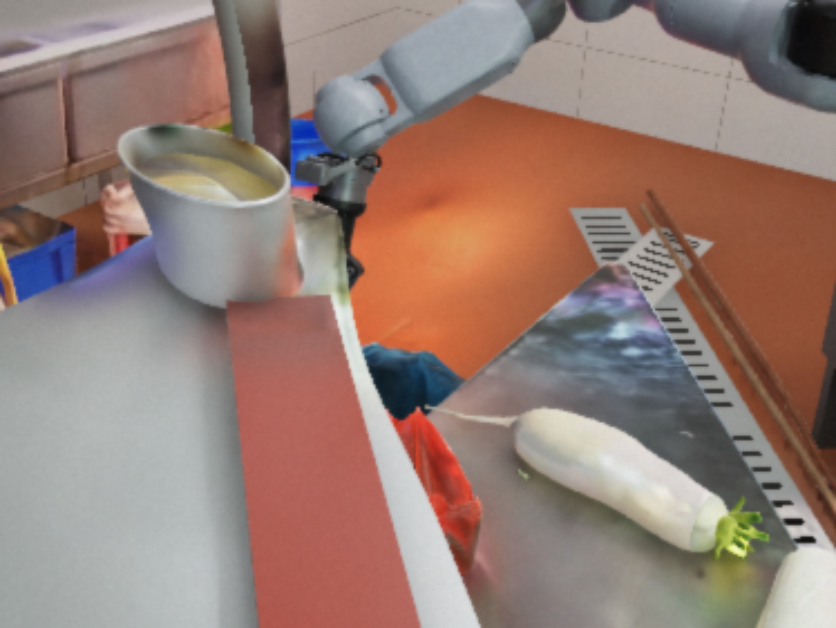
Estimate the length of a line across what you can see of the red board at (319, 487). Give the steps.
Physical span: about 5.9 cm
Opposite edges: (244, 495), (382, 481)
Span in pixels = sqrt((382 - 244)^2 + (495 - 481)^2) = 139 px
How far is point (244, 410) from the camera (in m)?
0.491
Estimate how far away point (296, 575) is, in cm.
39.8
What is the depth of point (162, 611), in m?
0.399
